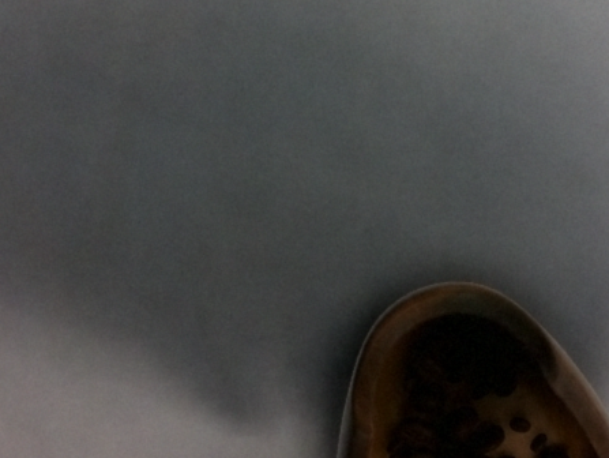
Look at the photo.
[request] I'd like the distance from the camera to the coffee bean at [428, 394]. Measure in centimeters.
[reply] 8 centimeters
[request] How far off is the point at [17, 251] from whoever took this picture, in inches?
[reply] 4 inches
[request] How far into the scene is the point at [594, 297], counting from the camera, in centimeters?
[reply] 8 centimeters
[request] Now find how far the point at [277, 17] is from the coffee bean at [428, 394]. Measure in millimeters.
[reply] 90 millimeters
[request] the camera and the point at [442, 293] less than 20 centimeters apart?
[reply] yes
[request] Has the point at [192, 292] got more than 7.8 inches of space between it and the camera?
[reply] no
